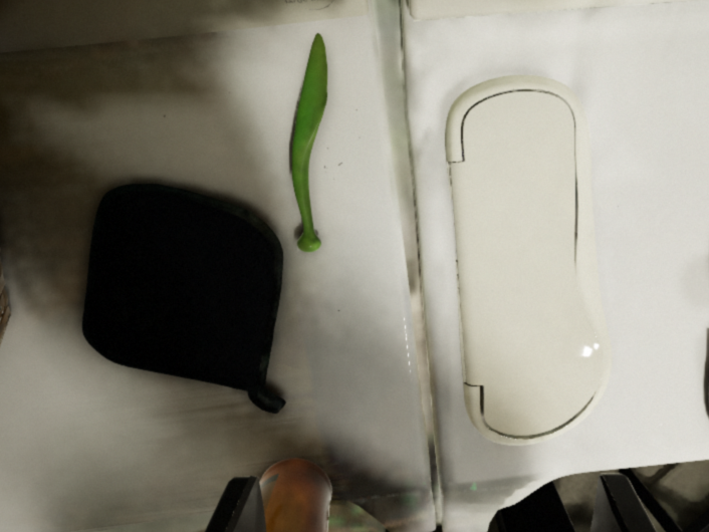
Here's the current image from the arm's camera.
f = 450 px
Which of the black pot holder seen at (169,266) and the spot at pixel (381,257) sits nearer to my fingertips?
the spot at pixel (381,257)
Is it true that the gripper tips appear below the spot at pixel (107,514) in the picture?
nope
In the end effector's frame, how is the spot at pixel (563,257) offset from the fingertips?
12.2 cm to the right, 4.9 cm down and 24.9 cm forward
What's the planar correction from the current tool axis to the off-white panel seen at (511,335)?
8.0 cm to the right and 11.7 cm down
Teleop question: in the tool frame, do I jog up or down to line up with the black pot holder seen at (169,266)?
down
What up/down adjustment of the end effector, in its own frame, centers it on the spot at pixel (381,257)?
5.2 cm down
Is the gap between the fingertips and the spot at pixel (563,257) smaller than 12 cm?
nope
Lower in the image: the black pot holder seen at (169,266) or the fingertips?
the fingertips
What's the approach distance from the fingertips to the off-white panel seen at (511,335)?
~23.9 cm
